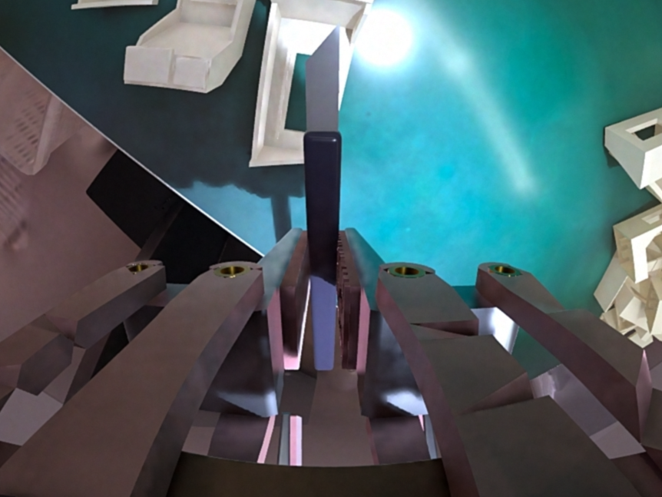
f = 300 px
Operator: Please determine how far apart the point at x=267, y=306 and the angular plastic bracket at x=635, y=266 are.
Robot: 34.7 cm
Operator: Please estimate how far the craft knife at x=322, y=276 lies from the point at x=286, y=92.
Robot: 12.2 cm
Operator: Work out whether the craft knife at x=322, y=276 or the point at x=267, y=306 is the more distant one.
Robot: the craft knife at x=322, y=276
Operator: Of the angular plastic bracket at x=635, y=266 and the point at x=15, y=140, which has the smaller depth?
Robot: the angular plastic bracket at x=635, y=266
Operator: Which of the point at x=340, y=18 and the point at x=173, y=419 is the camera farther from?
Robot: the point at x=340, y=18
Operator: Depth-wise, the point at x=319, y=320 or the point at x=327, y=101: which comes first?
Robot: the point at x=327, y=101
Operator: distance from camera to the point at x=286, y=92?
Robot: 16.4 cm
